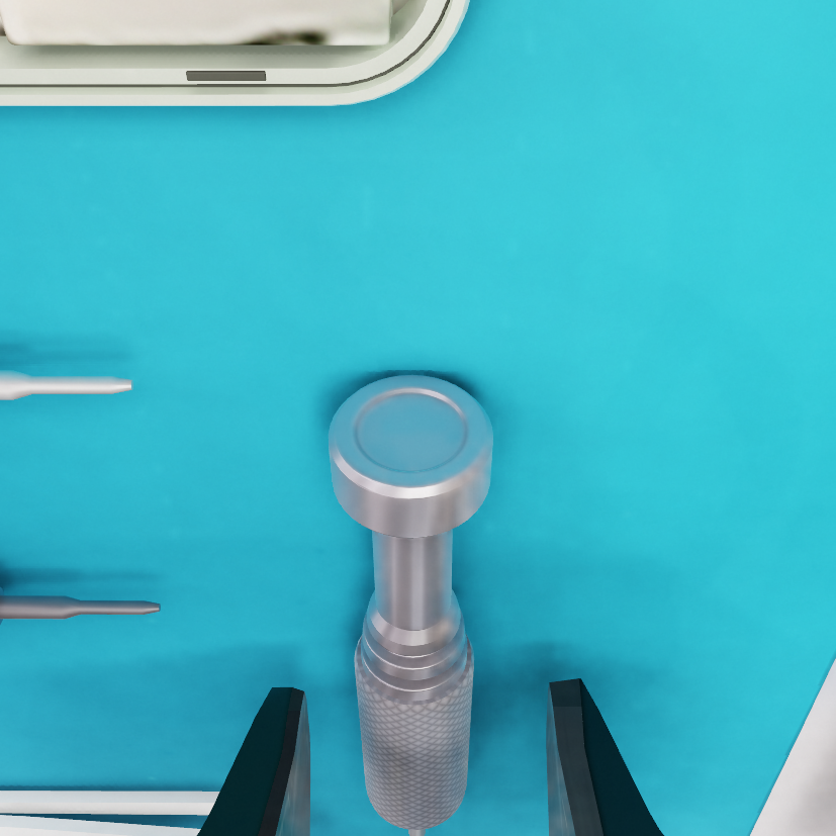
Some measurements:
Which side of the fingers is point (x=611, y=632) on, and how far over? 0.025 m to the right
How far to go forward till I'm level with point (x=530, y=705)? 0.018 m
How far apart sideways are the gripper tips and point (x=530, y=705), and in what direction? 0.015 m to the right
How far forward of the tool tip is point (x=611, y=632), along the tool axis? 0.010 m
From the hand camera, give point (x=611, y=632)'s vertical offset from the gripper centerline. 0.014 m up
